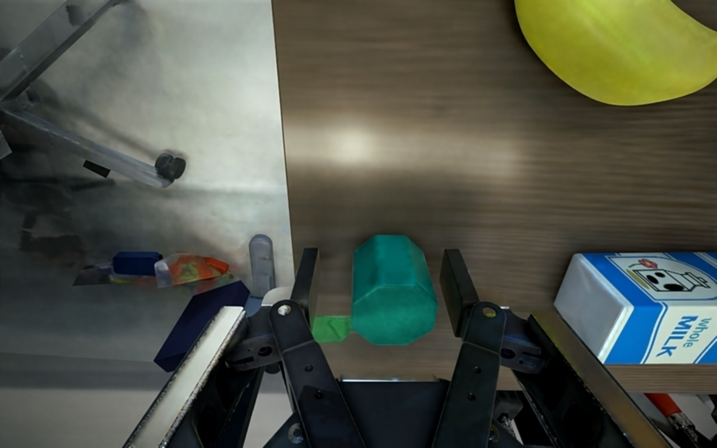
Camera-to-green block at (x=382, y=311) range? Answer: The depth is 14.4 cm.
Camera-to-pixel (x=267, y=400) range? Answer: The depth is 145.0 cm.
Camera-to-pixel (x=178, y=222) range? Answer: The depth is 97.3 cm.
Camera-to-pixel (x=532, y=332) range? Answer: The depth is 11.4 cm.
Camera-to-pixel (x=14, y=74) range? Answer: The depth is 63.3 cm.
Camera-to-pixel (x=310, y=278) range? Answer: The depth is 13.9 cm.
